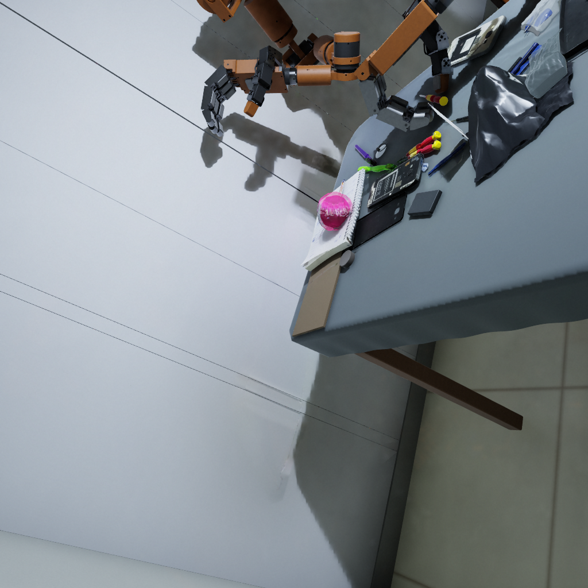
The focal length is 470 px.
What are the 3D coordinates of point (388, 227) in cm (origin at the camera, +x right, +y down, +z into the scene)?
(17.5, -12.3, 87.5)

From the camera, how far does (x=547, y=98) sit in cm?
65.6

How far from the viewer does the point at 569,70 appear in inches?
25.40

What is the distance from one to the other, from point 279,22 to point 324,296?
881 mm

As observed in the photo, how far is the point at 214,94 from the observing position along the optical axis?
1.244 m

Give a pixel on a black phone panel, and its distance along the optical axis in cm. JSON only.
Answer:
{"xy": [386, 215], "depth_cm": 90.3}

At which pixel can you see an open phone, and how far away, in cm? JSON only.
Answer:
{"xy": [489, 30], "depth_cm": 86.7}

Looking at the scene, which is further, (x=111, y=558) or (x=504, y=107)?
(x=111, y=558)

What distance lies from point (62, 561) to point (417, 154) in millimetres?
1017

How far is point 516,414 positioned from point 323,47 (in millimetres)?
1124

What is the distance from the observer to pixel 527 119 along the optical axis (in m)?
0.660

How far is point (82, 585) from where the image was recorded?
31.32 inches

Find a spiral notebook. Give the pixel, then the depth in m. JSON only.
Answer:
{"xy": [336, 239], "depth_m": 0.989}

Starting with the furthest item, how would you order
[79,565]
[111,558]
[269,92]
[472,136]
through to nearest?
[269,92] > [111,558] > [79,565] > [472,136]

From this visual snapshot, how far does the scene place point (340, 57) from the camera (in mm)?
1193

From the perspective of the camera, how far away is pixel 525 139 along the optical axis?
2.172 feet

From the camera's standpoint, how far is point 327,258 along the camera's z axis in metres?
1.017

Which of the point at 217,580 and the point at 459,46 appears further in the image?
the point at 217,580

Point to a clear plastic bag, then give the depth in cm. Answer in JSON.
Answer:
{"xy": [540, 78], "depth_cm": 66.4}

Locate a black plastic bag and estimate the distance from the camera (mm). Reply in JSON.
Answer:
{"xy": [494, 118], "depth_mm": 698}

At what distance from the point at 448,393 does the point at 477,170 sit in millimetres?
630

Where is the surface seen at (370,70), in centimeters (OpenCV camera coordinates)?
(13.6, -39.5, 83.6)
